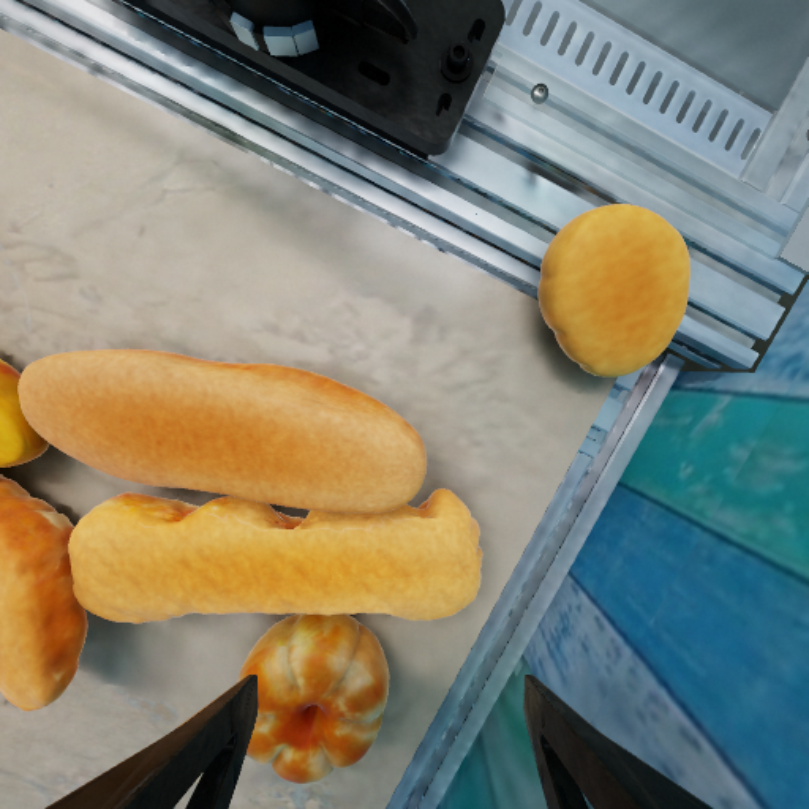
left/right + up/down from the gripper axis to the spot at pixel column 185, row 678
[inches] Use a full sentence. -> To center the spot at pixel column 185, row 678 on the tool axis, the gripper moves 5.4 inches to the left and 3.5 inches down.
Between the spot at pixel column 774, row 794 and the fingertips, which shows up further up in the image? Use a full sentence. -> In the image, the fingertips appear further up.
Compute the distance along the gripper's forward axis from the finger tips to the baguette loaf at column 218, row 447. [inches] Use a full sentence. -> Measured along the approach axis, the fingertips are short of the baguette loaf at column 218, row 447 by 1.9 inches.
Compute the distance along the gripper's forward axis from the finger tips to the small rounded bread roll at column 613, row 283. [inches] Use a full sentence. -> Measured along the approach axis, the fingertips are short of the small rounded bread roll at column 613, row 283 by 2.1 inches.
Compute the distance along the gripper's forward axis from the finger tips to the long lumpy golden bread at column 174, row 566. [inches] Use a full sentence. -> Measured along the approach axis, the fingertips are short of the long lumpy golden bread at column 174, row 566 by 2.3 inches.
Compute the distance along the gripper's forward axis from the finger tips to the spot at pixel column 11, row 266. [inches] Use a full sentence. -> Measured along the approach axis, the fingertips are short of the spot at pixel column 11, row 266 by 3.4 inches.
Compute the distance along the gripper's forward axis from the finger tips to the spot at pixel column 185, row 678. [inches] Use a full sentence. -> Measured along the approach axis, the fingertips are short of the spot at pixel column 185, row 678 by 4.0 inches.
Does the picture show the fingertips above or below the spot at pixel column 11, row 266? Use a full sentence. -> In the picture, the fingertips are below the spot at pixel column 11, row 266.
